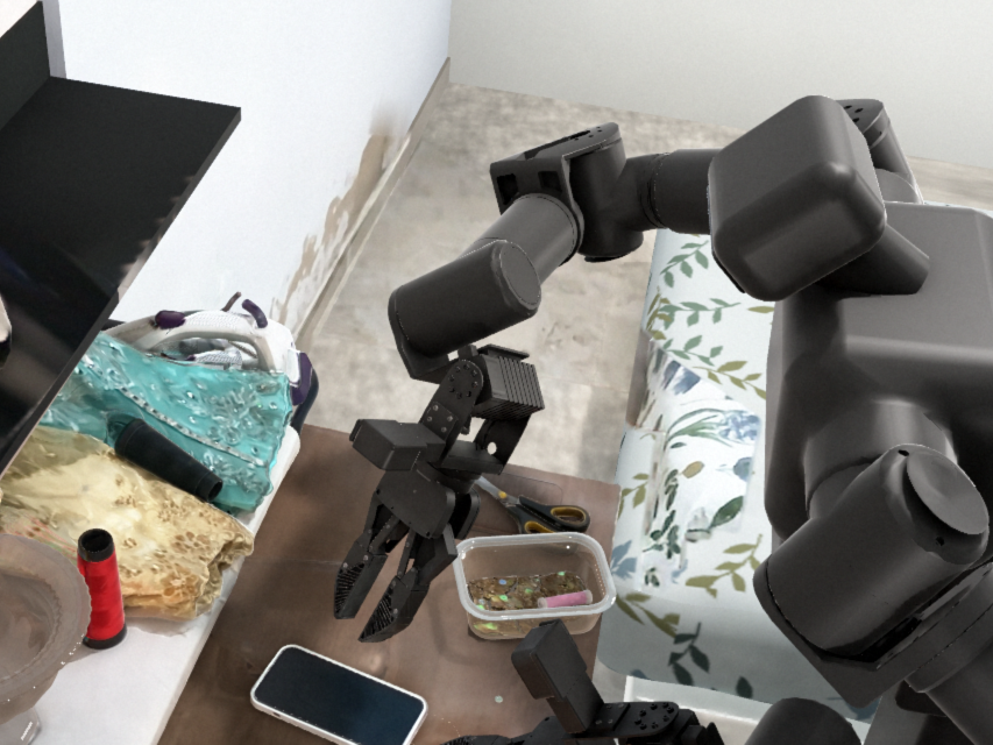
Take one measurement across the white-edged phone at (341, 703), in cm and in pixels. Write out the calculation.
Real span ≈ 16.2 cm
Edge pixels: (263, 671), (415, 734)
Apparent span = sqrt((415 - 263)^2 + (734 - 671)^2) = 165 px
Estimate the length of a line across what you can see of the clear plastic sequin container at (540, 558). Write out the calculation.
Real span ≈ 15.9 cm
Edge pixels: (457, 589), (613, 581)
Apparent span = sqrt((613 - 457)^2 + (589 - 581)^2) = 156 px
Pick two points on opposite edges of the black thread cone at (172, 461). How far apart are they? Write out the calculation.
Real span ≈ 11.8 cm
Edge pixels: (120, 431), (221, 489)
Apparent span = sqrt((221 - 120)^2 + (489 - 431)^2) = 116 px
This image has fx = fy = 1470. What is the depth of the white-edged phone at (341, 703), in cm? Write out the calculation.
Distance from the camera = focal length * real span / apparent span = 1470 * 16.2 / 165 = 144.3 cm
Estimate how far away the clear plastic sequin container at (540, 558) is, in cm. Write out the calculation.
Distance from the camera = focal length * real span / apparent span = 1470 * 15.9 / 156 = 149.8 cm
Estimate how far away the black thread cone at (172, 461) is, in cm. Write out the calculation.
Distance from the camera = focal length * real span / apparent span = 1470 * 11.8 / 116 = 149.5 cm
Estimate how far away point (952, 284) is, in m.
1.064
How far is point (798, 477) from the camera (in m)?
1.059
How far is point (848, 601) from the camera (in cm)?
92.7
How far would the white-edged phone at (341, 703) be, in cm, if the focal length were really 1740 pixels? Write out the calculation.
Distance from the camera = focal length * real span / apparent span = 1740 * 16.2 / 165 = 170.8 cm
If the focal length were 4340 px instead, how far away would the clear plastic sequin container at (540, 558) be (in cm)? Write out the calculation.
Distance from the camera = focal length * real span / apparent span = 4340 * 15.9 / 156 = 442.3 cm
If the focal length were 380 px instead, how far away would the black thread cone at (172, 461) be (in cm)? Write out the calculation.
Distance from the camera = focal length * real span / apparent span = 380 * 11.8 / 116 = 38.7 cm
